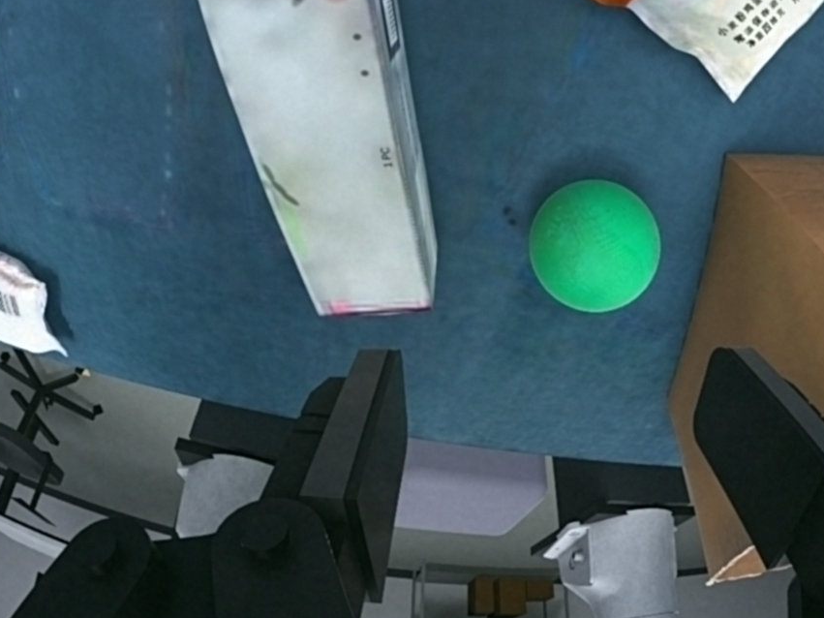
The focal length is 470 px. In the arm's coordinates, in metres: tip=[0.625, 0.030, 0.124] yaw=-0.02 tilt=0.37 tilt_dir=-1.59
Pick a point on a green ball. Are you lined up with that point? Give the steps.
Green ball: at (588, 267)
Going straight down, the gripper lands at: (506, 90)
Error right in the picture ≈ 0.033 m
Error up in the picture ≈ -0.053 m
Picture right, in the arm's axes = (cos(yaw), sin(yaw)) = (cos(-0.02), sin(-0.02)) = (1.000, -0.020)
Picture up, in the arm's axes = (-sin(yaw), cos(yaw)) = (0.020, 1.000)
Move = error right × picture right + error up × picture up = 0.033 × (1.000, -0.020) + (-0.053) × (0.020, 1.000) = (0.032, -0.054) m
Target = tip + move = (0.625, 0.030) + (0.032, -0.054) = (0.657, -0.024) m
Length of the move = √(0.032² + (-0.054)²) = 0.063 m
Lined up (within 0.02 m)? 0.063 ≥ 0.02, so no
